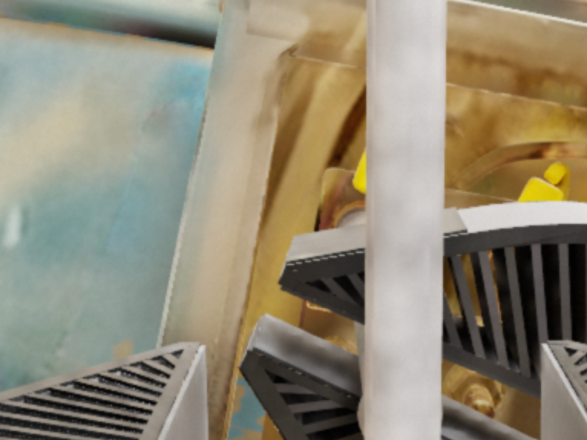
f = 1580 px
> How far is the point at [301, 17] from the point at [451, 242], in millimetres? Format: JSON
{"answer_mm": 138}
> In this picture, how far from the camera is the point at [501, 433], in millimetres? Format: JSON
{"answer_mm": 225}
> I need to know which of the point at [451, 242] and the point at [301, 17] is farther from the camera. Format: JSON
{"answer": "point at [301, 17]"}
